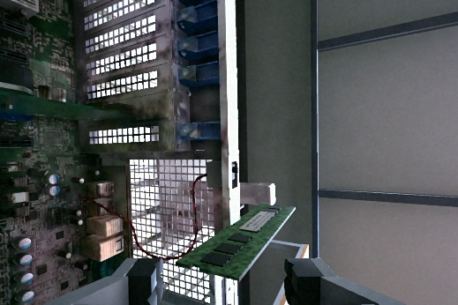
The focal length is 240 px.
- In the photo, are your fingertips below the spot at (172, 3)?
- Yes.
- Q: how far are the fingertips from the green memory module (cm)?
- About 2.5 centimeters.
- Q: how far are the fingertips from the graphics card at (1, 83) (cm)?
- About 13.9 centimeters.
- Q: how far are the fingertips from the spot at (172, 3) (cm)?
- About 17.6 centimeters.
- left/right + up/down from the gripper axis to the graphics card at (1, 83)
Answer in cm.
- Left 10.8 centimeters, up 8.6 centimeters.
